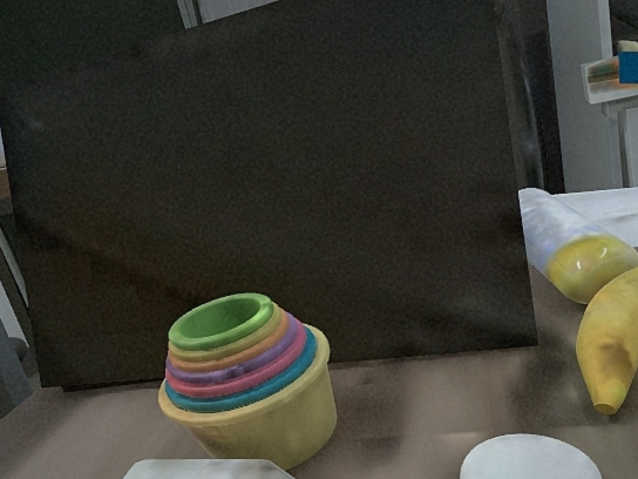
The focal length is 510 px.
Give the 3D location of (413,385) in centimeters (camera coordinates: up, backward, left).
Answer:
(-8.1, -28.7, -5.2)

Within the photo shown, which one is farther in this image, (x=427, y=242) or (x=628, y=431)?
(x=427, y=242)

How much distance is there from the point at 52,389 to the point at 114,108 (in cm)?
22.9

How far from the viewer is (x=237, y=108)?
29.7 centimetres

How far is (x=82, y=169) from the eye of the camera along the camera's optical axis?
0.334 m

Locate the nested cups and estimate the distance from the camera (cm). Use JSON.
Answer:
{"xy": [263, 392], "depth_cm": 22.4}

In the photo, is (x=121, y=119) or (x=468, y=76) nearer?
(x=468, y=76)

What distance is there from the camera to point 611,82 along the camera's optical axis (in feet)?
3.507

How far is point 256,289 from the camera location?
0.321 metres

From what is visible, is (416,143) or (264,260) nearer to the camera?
(416,143)

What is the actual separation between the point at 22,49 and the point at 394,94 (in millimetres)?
2023

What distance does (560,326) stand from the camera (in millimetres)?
308

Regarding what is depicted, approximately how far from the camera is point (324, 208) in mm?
298

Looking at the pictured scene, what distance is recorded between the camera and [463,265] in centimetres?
29.0

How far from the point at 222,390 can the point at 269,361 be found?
2.4 centimetres

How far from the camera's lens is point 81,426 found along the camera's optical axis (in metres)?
0.332

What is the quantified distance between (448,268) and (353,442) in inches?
4.22

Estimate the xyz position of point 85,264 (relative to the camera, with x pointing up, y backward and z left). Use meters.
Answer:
(-0.017, -0.347, 0.160)
